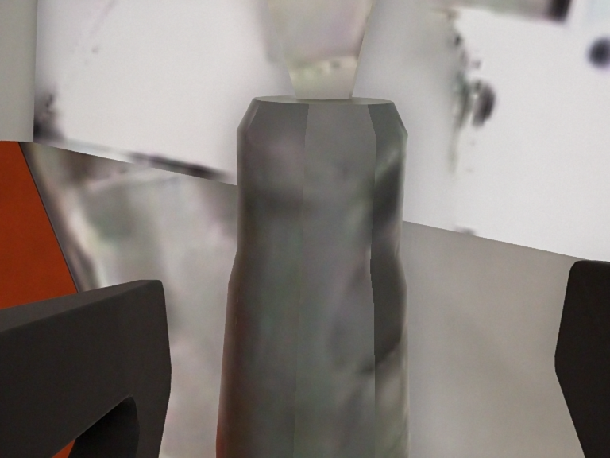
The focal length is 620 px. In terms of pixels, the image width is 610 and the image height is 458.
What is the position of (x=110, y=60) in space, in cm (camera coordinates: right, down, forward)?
(-3.8, -3.3, 11.9)

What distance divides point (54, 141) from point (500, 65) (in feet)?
0.288

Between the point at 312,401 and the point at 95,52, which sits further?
the point at 95,52

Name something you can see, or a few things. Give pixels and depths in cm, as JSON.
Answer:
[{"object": "chisel", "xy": [314, 390], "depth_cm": 9.2}]

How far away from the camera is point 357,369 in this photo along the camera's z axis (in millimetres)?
93

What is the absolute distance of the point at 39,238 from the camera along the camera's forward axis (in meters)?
0.211

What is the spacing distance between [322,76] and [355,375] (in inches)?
1.81

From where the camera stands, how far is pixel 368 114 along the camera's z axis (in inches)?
3.44

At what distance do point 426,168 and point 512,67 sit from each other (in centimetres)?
2.2

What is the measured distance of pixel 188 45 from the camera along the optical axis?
0.115 metres

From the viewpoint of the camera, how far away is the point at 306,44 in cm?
9.4

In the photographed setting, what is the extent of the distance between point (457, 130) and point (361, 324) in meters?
0.040

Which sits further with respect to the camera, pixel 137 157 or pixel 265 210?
pixel 137 157

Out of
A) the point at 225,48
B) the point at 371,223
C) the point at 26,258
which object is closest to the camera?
the point at 371,223

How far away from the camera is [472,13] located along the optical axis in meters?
0.104

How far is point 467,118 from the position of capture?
10.8 centimetres

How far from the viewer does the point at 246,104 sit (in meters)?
0.116

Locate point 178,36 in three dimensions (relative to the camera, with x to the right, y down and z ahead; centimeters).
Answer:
(-2.4, -3.6, 11.5)
